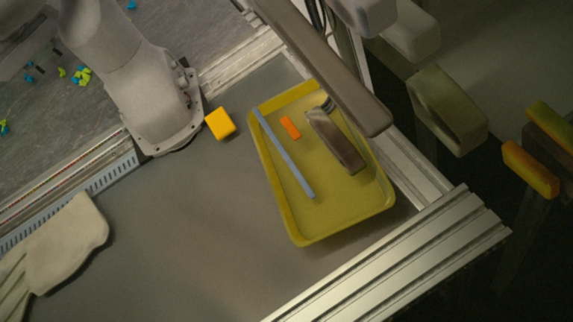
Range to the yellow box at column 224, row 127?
0.736 m
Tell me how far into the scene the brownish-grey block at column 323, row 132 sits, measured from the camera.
0.610 m
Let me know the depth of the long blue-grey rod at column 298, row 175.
0.619 m
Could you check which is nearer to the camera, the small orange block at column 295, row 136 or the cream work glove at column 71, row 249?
the small orange block
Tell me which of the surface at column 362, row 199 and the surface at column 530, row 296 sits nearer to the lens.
the surface at column 362, row 199
